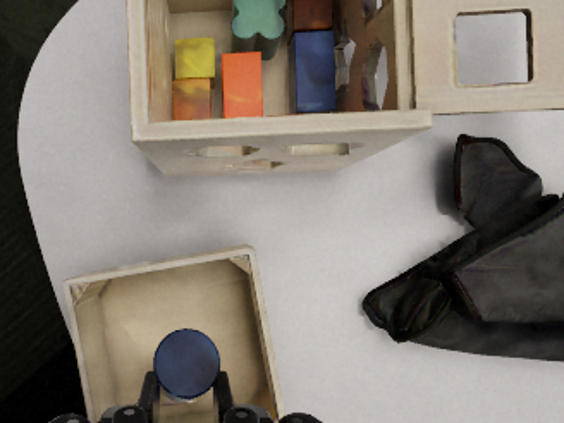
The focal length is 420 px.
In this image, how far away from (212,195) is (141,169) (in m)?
0.062

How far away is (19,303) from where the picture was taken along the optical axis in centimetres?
96.6

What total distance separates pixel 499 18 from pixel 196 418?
0.388 metres

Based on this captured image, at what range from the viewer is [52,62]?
1.039 ft

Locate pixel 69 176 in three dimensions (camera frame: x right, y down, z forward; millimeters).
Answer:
(-178, -29, 316)

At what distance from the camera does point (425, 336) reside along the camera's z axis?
0.330m

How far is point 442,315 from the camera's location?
32.4 centimetres

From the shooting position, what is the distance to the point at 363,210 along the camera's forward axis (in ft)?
1.161

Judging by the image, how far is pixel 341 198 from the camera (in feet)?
1.153

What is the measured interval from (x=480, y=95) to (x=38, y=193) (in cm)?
30.6

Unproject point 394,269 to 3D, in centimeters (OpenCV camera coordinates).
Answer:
(8.0, 4.7, 35.6)

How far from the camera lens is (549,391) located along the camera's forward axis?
37.2cm

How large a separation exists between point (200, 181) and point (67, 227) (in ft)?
0.382

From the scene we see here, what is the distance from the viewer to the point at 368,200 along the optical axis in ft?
1.164

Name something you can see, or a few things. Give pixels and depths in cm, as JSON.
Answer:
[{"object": "reddish-brown cube", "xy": [301, 11], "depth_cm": 31.8}, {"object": "yellow cube", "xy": [202, 50], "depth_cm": 30.5}, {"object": "black cloth", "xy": [523, 293], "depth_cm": 32.7}, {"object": "green clover block", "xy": [260, 21], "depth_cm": 30.1}, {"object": "blue cylinder", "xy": [191, 377], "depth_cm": 16.9}]
